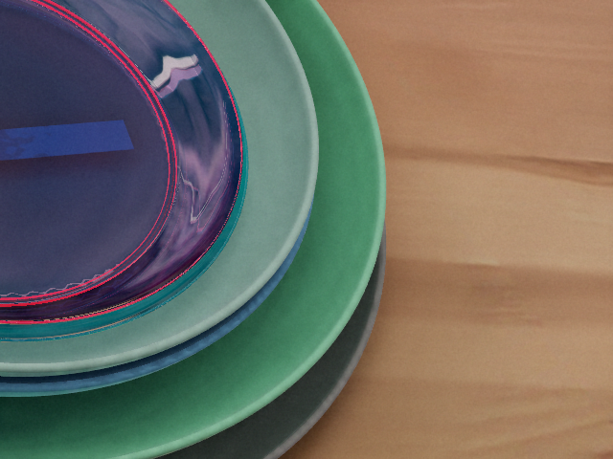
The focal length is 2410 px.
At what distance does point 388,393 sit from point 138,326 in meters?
0.092

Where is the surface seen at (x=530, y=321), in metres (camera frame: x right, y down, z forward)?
(0.070, 0.029, 0.757)

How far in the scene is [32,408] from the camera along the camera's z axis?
0.665 metres

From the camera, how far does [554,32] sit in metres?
0.847

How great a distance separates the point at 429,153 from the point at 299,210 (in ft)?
0.370

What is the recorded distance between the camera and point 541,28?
0.846m

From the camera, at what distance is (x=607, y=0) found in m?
0.866

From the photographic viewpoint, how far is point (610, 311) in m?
0.770

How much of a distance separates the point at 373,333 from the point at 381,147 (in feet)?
0.187

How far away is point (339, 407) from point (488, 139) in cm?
13.2

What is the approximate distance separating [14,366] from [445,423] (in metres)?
0.154

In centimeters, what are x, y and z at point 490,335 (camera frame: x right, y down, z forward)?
(5.7, 3.3, 74.9)

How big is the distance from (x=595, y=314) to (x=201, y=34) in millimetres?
153

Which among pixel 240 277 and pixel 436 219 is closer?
pixel 240 277

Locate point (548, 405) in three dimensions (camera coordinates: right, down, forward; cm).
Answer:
(7.4, 5.4, 73.7)

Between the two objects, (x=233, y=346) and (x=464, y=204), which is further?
(x=464, y=204)

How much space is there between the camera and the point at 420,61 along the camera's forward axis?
81.7 cm

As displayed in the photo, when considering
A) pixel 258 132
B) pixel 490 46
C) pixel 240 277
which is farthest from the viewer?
pixel 490 46

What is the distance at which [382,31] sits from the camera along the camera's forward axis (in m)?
0.822

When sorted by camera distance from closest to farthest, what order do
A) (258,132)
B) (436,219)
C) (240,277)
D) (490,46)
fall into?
1. (240,277)
2. (258,132)
3. (436,219)
4. (490,46)

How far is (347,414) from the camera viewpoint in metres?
0.713

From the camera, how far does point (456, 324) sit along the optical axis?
2.452 feet

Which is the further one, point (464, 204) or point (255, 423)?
point (464, 204)
